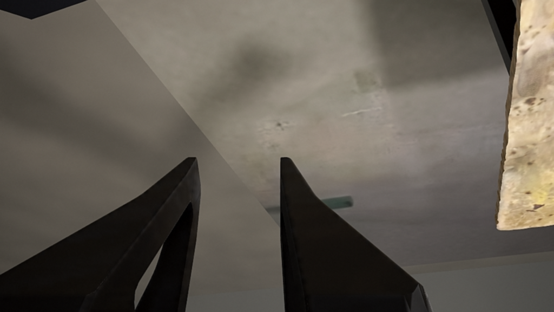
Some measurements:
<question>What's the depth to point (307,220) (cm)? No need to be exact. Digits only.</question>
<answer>9</answer>
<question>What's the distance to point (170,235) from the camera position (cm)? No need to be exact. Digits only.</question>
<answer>13</answer>
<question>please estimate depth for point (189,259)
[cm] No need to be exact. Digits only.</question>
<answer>13</answer>
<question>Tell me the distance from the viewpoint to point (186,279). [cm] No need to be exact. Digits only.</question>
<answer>13</answer>
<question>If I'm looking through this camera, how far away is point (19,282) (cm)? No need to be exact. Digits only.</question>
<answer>7</answer>
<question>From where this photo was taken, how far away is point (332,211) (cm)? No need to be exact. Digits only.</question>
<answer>10</answer>
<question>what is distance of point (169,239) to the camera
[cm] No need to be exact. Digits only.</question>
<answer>13</answer>
